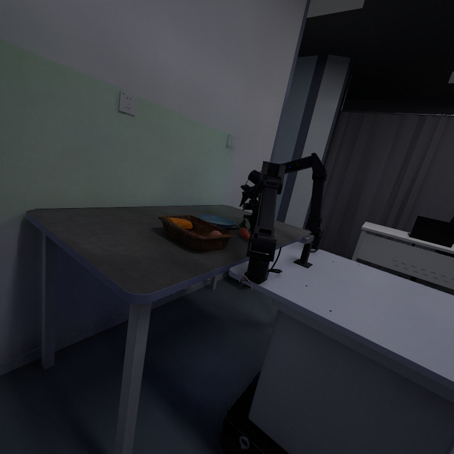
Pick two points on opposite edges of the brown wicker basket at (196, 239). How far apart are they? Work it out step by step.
Actual size ≈ 29.7 cm
Edges: (158, 216), (225, 246)
Size in pixels = √((225 − 158)² + (246 − 216)²) = 73 px
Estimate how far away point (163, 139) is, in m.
1.370
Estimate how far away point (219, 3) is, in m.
1.396
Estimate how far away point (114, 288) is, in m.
0.579
